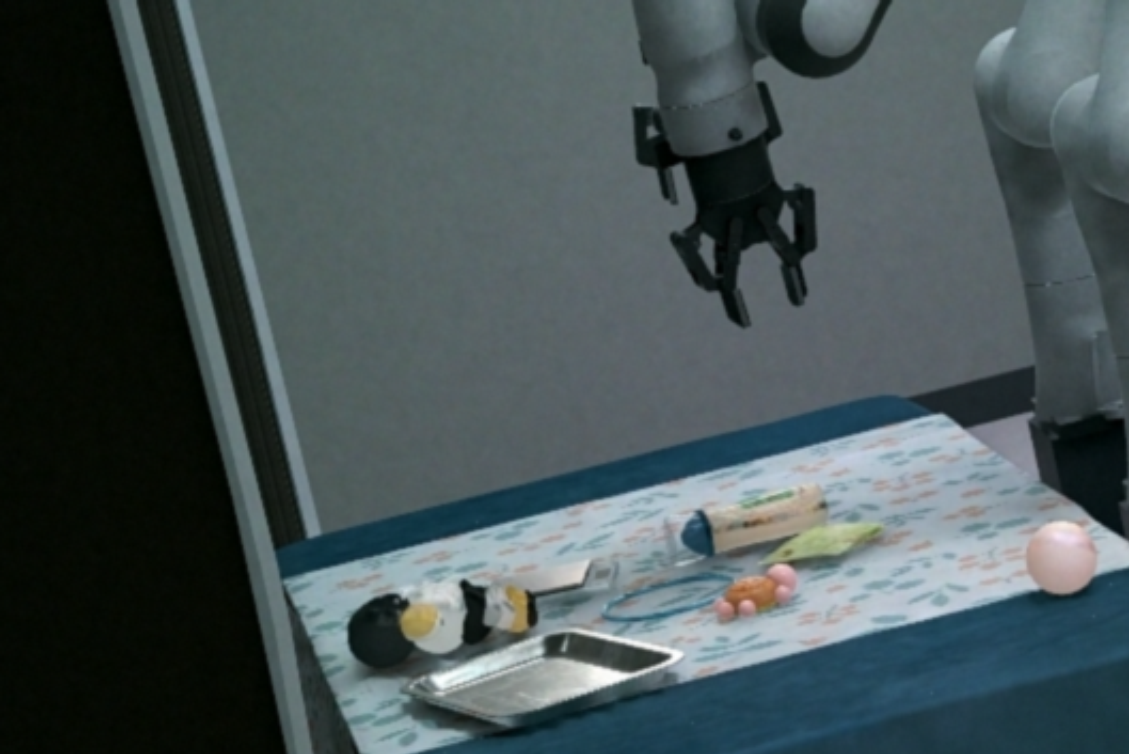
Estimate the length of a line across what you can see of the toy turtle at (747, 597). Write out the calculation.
True size ≈ 8.5 cm
Edges: (715, 612), (796, 576)
Size in the image = √((796 − 715)² + (612 − 576)²) = 89 px
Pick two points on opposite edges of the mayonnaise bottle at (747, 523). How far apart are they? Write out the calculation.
True size ≈ 16.1 cm
Edges: (666, 543), (827, 504)
Size in the image = √((827 − 666)² + (543 − 504)²) = 166 px
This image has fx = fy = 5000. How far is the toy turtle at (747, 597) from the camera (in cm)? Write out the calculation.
Depth = focal length × true size / size in the image = 5000 × 8.5 / 89 = 477.5 cm
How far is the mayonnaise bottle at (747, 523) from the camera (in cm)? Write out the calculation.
Depth = focal length × true size / size in the image = 5000 × 16.1 / 166 = 484.9 cm
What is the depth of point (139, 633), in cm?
397.3
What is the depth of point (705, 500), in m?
5.12
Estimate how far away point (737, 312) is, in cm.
447.8
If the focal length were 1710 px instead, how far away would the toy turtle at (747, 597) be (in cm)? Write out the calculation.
Depth = focal length × true size / size in the image = 1710 × 8.5 / 89 = 163.3 cm
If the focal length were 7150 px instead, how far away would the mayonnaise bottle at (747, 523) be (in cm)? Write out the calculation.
Depth = focal length × true size / size in the image = 7150 × 16.1 / 166 = 693.5 cm
